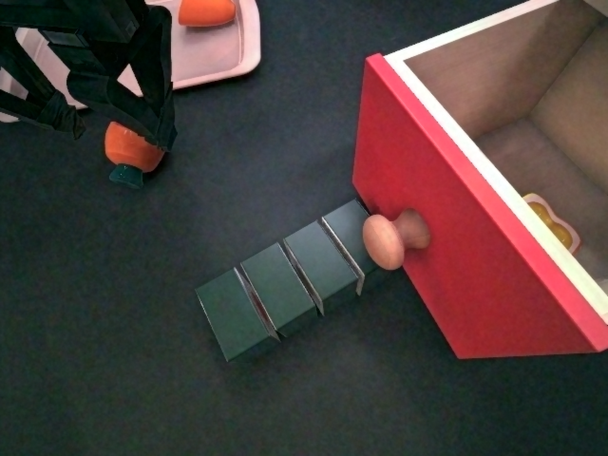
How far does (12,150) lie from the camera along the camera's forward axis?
0.250 metres

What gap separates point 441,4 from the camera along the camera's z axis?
0.283 meters

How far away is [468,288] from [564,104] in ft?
0.465

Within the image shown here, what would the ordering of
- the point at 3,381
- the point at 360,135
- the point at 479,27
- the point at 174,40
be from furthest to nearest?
the point at 174,40
the point at 3,381
the point at 360,135
the point at 479,27

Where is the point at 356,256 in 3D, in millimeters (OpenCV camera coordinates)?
(25, 14, 150)

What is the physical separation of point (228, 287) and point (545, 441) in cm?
16.4

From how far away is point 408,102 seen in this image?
110mm

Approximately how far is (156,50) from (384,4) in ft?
0.763

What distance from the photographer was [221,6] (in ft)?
0.894

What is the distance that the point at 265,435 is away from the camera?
157mm

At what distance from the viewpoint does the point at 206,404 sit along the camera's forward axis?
16.5 centimetres

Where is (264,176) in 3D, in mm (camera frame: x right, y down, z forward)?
(-27, -36, 221)

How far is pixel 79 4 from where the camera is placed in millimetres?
101

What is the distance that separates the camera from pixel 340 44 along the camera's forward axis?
0.890ft

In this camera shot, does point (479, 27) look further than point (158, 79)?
No

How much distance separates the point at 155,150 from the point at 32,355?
0.140 meters

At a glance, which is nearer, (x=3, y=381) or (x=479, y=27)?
(x=479, y=27)

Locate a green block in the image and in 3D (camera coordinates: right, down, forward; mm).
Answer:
[324,288], at (9, 28, 146)
